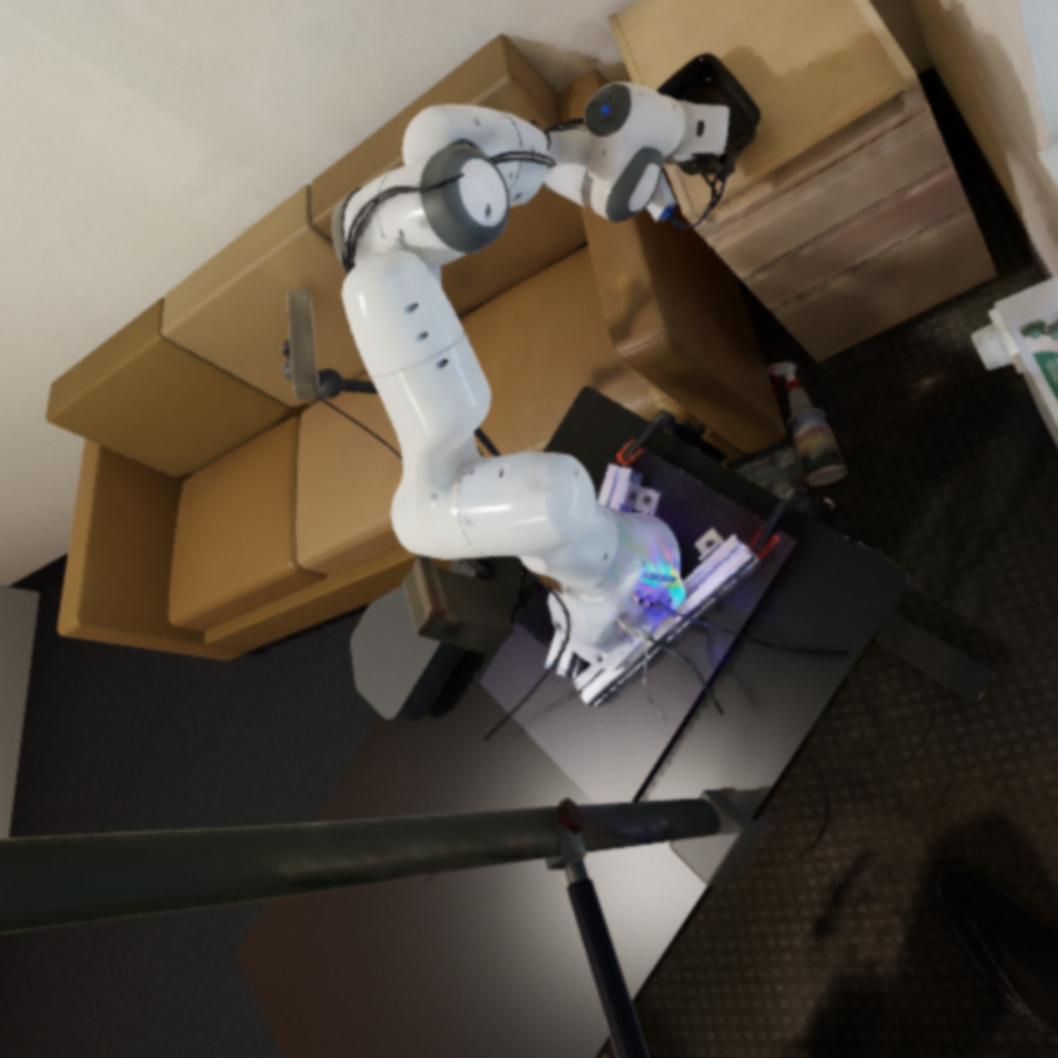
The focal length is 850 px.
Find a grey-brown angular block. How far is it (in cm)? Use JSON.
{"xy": [473, 611], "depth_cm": 120.1}
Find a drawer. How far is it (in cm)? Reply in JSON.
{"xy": [923, 203], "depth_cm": 148.9}
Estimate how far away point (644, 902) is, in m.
1.108
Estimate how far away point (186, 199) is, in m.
1.995
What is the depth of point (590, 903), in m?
0.765
